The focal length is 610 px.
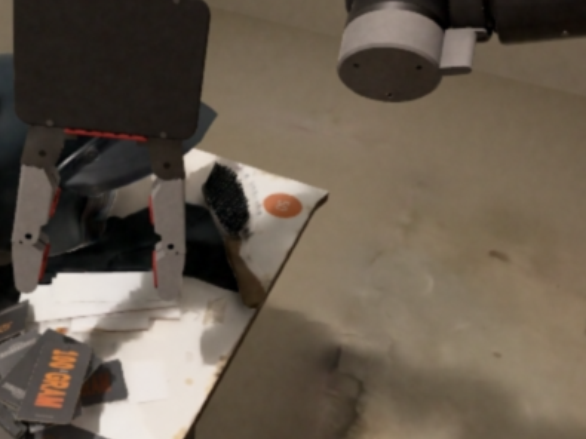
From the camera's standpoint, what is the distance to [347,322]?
5.731 feet

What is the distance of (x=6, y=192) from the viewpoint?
64.3 cm

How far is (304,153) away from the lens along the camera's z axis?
2393mm

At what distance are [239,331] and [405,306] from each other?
1.182 m

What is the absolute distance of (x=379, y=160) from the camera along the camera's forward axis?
241.5 centimetres

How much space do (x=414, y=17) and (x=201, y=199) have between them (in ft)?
1.784

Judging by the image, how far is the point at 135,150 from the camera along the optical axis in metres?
0.701

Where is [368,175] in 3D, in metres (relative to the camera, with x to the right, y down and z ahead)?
(0.280, -0.164, 2.328)

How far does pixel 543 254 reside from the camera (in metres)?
2.096

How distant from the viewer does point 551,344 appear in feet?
5.857

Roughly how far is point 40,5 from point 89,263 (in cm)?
40.0

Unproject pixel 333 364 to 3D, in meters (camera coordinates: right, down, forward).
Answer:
(0.103, 0.387, 1.627)

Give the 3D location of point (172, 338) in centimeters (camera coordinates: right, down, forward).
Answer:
(-14.2, 14.0, 69.8)

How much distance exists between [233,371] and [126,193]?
31.73 inches

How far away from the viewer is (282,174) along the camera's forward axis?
2267 mm

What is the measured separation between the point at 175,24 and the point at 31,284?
0.261 meters

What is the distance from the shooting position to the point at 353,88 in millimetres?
466
